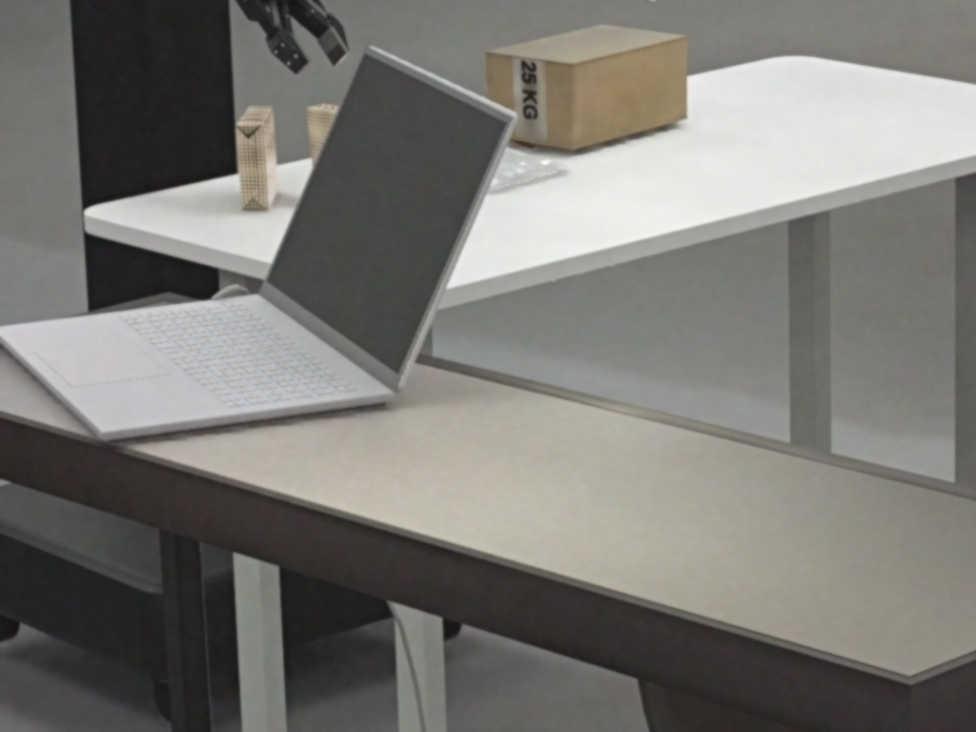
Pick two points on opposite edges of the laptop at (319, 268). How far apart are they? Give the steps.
Physical size ≈ 41.4 cm
Opposite edges: (100, 438), (517, 117)
Apparent size = √((517 - 100)² + (438 - 117)²) = 526 px
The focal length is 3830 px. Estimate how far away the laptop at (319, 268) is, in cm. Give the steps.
Distance from the camera = focal length × physical size / apparent size = 3830 × 41.4 / 526 = 301.4 cm
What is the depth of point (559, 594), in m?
2.606
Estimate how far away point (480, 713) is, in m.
5.033
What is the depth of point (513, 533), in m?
2.706
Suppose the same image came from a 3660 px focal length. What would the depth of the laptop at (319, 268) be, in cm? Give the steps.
Distance from the camera = focal length × physical size / apparent size = 3660 × 41.4 / 526 = 288.1 cm
